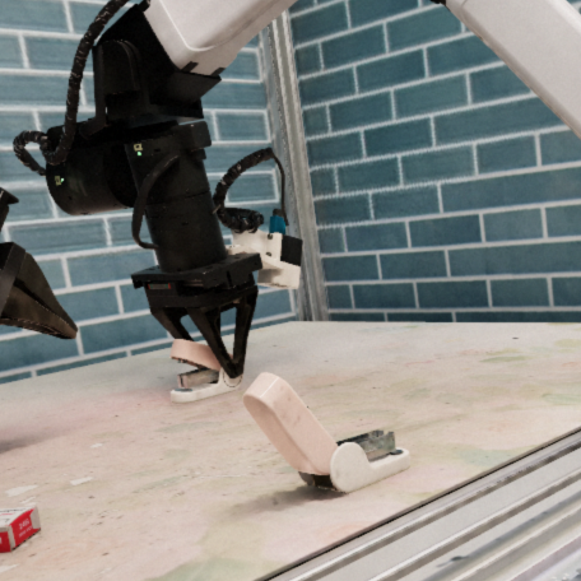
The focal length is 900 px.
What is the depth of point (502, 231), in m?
1.097
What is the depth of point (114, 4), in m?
0.649
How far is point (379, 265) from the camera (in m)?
1.248
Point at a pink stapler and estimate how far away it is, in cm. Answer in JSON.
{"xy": [201, 385], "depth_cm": 77.7}
